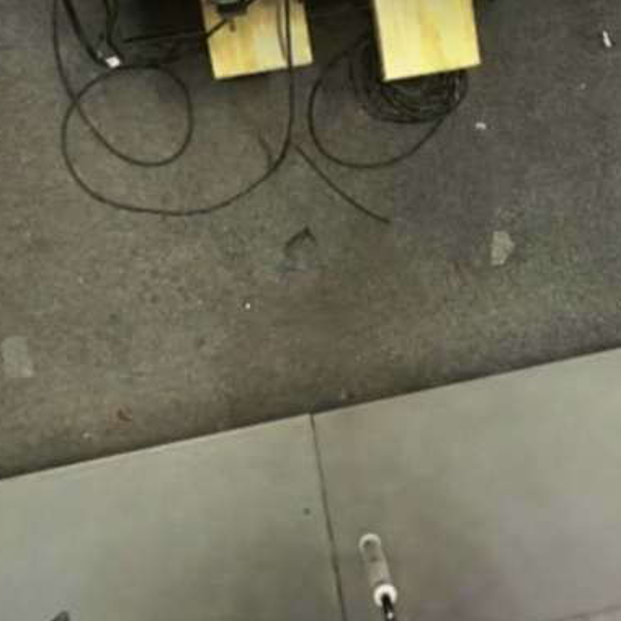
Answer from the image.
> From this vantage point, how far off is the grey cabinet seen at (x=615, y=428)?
0.96 metres
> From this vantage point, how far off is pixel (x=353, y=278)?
1.32 metres
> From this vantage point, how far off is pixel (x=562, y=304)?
1.35 metres
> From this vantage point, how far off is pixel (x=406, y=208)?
1.31 metres
